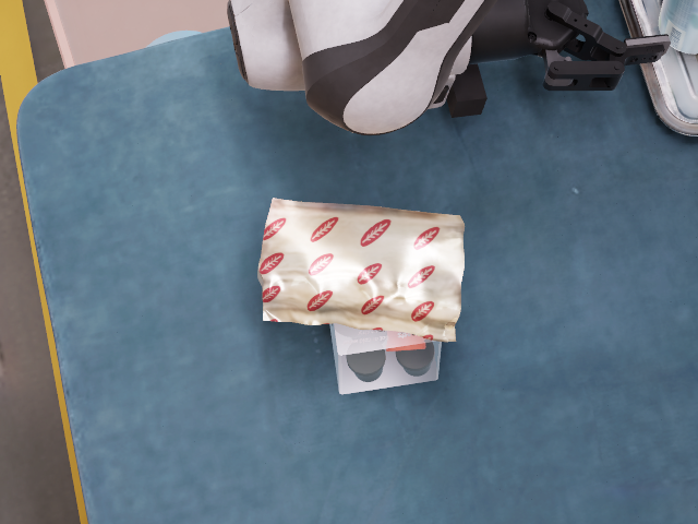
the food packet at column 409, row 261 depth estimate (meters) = 1.38
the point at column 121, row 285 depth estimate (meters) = 1.49
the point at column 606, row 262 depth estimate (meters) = 1.50
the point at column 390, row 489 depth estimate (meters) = 1.42
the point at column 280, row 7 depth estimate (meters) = 1.37
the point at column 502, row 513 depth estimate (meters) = 1.41
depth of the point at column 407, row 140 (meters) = 1.55
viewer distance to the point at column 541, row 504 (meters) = 1.41
